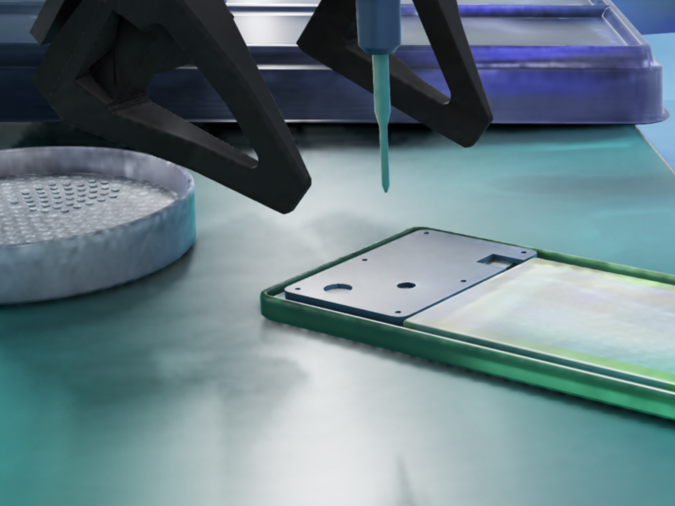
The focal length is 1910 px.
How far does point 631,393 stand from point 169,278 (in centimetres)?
17.7

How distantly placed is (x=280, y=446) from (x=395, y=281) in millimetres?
101

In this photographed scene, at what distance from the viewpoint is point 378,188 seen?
689 millimetres

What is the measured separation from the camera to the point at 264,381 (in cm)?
51.6

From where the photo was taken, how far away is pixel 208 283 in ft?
1.958

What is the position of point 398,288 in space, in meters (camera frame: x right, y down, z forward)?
(0.018, 0.010, 0.557)

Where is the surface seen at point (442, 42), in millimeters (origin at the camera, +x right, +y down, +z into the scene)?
(33, -66, 601)

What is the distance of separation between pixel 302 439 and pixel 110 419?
53mm

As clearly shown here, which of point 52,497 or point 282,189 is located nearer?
point 52,497

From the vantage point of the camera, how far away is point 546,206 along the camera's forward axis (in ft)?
2.161

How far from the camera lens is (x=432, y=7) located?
600mm

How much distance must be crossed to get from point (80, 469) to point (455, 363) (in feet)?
0.360

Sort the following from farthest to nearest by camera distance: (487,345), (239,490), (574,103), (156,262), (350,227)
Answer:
(574,103) > (350,227) > (156,262) > (487,345) > (239,490)

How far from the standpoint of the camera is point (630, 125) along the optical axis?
2.486 feet

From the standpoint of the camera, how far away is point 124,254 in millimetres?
594

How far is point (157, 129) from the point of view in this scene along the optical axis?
54.7 centimetres

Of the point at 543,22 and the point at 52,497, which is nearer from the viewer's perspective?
the point at 52,497
